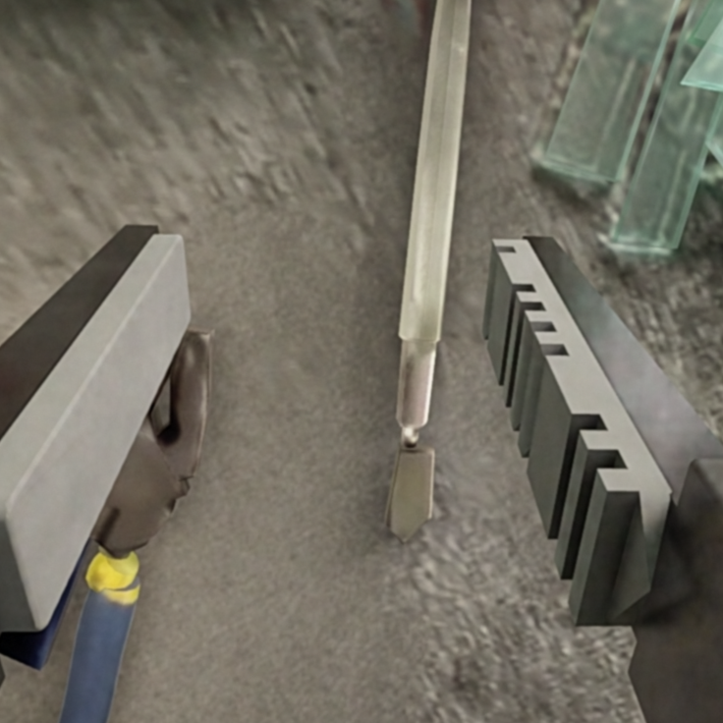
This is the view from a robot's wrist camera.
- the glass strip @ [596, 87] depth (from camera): 18.8 cm.
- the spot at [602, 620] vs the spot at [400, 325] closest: The spot at [602, 620].
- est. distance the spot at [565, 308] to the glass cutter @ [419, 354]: 12.7 cm.
